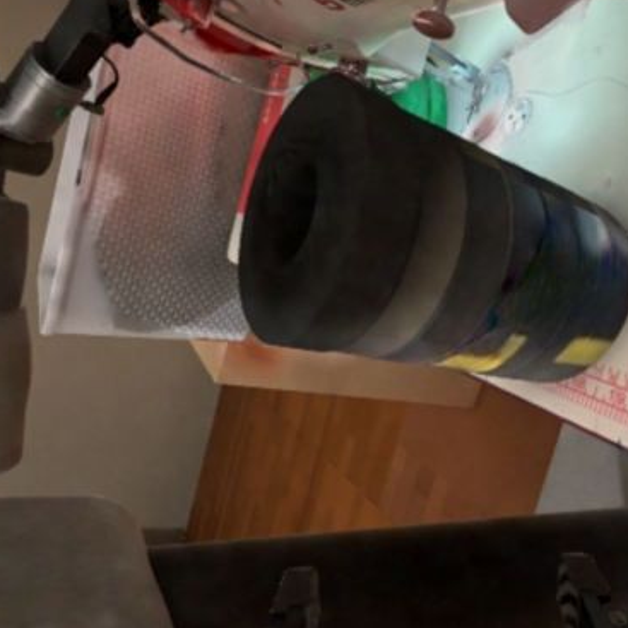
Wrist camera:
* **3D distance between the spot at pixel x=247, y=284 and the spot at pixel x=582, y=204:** 17 cm
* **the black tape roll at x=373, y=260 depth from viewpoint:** 19 cm
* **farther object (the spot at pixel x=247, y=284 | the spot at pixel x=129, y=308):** the spot at pixel x=129, y=308
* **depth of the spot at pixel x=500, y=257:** 22 cm
